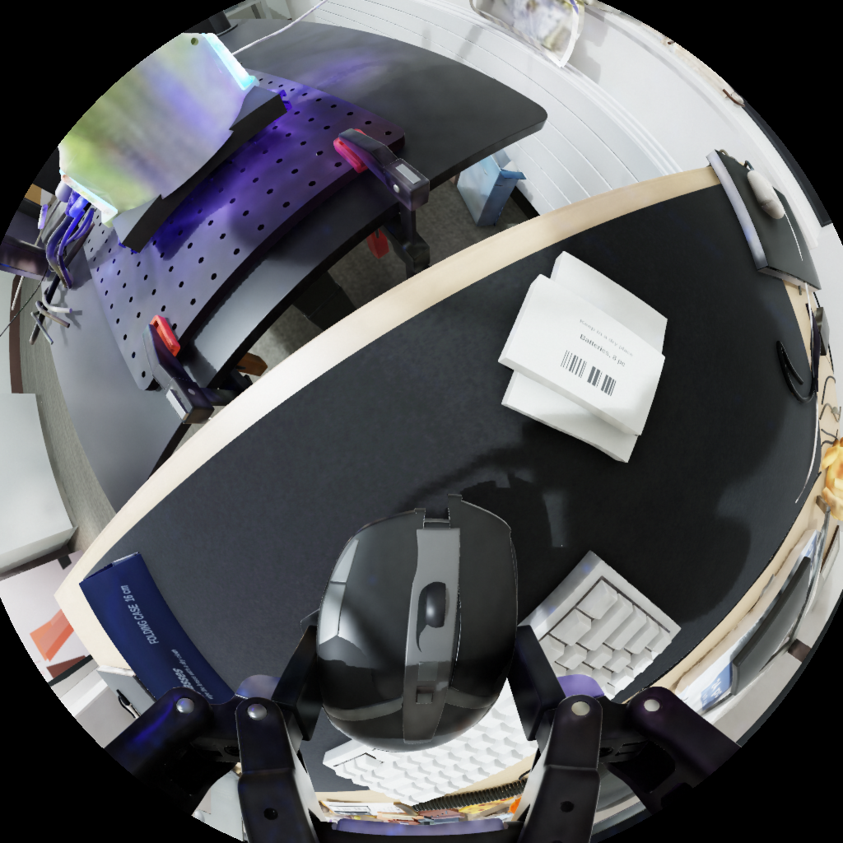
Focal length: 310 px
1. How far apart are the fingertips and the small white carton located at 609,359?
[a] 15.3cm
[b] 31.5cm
a
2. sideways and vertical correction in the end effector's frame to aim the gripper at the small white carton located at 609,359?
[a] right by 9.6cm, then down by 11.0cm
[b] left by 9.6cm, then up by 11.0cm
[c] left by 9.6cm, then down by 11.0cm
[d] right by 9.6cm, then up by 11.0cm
d
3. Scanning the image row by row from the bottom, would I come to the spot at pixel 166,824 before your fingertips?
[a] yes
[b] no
a
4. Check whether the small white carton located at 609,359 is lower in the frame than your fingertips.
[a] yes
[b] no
b
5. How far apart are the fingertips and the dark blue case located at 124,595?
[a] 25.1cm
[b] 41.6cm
a
